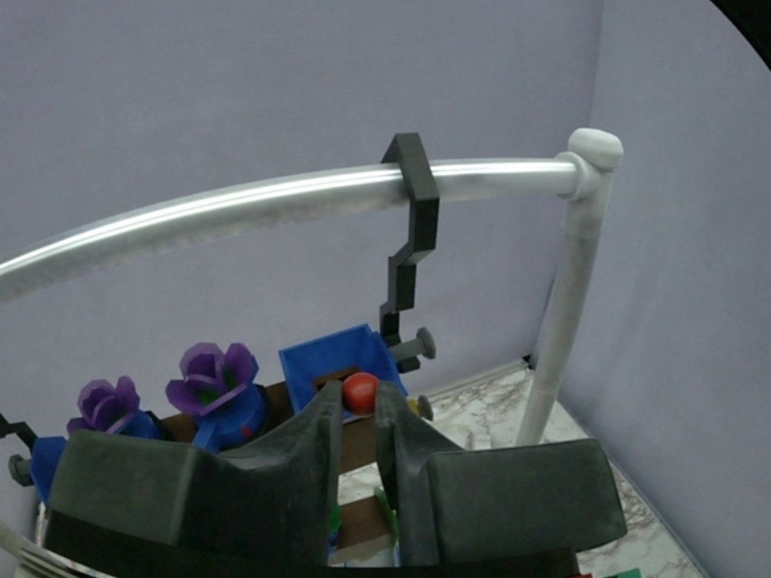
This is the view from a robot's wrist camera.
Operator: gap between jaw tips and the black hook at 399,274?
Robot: ~0.052 meters.
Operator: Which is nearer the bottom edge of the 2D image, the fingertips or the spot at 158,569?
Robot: The spot at 158,569.
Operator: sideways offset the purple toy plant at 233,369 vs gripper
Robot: Left: 0.066 meters.
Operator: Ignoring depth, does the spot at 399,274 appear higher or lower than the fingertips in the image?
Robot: Higher.
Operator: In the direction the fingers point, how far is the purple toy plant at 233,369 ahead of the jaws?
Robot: ~0.020 meters.
